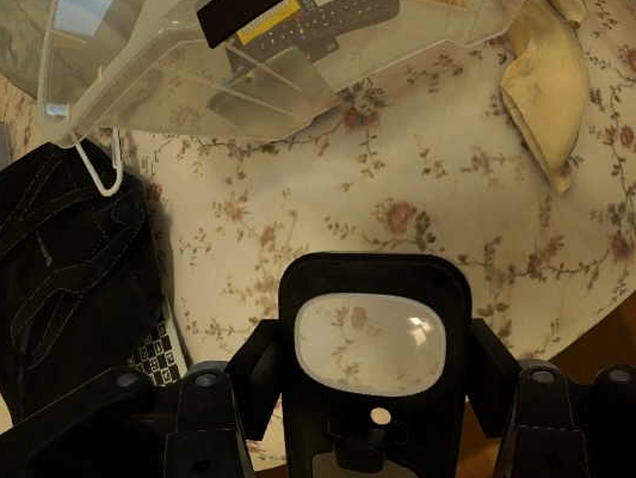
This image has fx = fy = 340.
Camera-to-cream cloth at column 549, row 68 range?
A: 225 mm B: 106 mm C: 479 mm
A: 225 mm
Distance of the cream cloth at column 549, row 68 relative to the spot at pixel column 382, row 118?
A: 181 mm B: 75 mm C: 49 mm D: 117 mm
A: 181 mm
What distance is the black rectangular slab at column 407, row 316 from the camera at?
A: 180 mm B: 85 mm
B: 85 mm
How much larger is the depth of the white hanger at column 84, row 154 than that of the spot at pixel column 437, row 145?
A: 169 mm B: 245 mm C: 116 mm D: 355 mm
C: 116 mm
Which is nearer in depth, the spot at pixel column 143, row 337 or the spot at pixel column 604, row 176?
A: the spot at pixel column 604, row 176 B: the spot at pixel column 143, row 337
A: the spot at pixel column 604, row 176
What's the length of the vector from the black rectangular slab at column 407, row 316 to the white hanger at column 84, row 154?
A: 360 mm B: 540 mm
B: 540 mm
